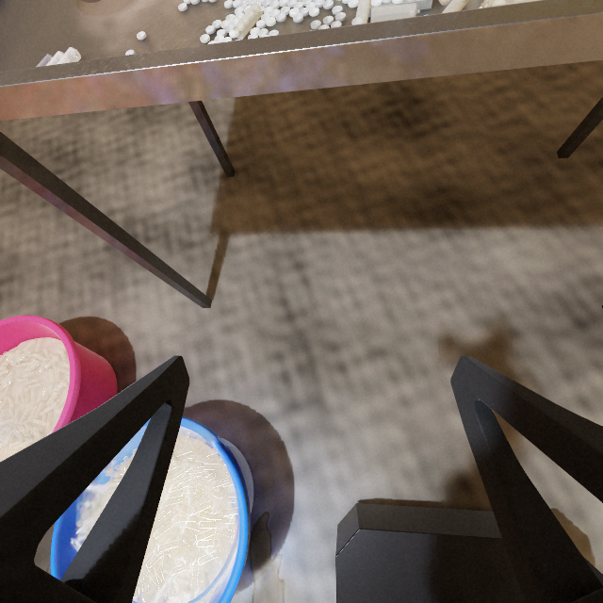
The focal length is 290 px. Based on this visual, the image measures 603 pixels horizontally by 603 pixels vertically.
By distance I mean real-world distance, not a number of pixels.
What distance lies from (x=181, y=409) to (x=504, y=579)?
97.5 cm

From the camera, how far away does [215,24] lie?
1.274 feet

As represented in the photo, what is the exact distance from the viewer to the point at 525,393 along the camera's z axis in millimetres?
78

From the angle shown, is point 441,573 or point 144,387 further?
point 441,573

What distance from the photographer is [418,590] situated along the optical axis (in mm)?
686

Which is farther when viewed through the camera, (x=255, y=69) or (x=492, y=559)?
(x=492, y=559)

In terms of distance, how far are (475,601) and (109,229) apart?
1.24m

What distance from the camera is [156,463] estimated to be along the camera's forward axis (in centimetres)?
8.7

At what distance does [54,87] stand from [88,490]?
3.258 ft

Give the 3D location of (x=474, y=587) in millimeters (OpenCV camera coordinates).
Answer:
(401, 664, 674)

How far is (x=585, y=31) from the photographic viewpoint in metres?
0.26

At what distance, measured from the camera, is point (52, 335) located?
1.14m

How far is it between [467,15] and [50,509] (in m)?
0.42

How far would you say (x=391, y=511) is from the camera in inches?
34.23

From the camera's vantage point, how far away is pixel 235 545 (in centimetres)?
91.9

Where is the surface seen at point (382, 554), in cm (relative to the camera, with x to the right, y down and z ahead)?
(19.9, 62.6, 71.8)

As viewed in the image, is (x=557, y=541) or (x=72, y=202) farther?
(x=72, y=202)
